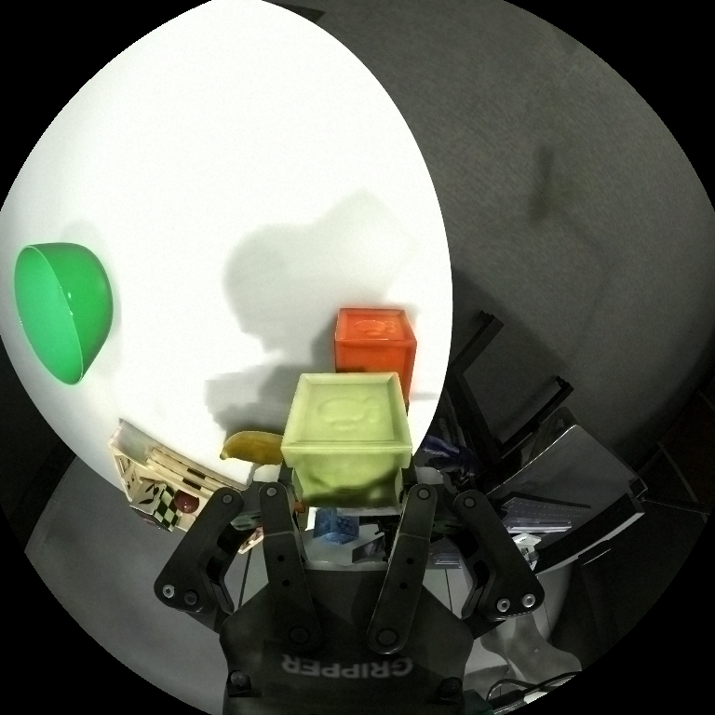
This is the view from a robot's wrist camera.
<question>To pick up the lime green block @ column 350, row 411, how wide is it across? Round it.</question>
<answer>5 cm</answer>
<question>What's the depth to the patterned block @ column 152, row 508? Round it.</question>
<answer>33 cm</answer>
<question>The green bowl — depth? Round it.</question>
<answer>12 cm</answer>
